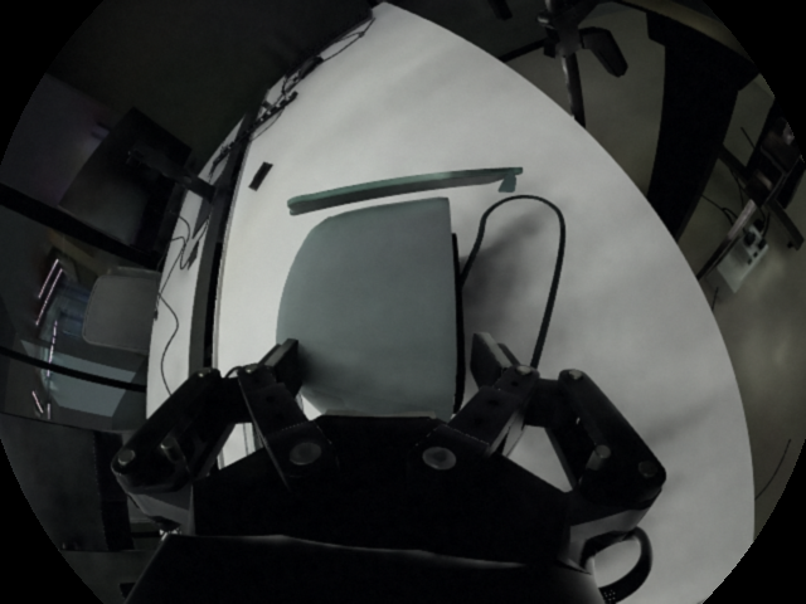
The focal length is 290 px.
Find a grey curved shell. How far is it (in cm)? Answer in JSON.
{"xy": [397, 288], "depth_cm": 14.2}
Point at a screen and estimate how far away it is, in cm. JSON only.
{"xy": [142, 180], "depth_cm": 60.2}
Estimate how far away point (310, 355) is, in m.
0.122
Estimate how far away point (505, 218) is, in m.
0.257
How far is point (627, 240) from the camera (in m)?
0.190
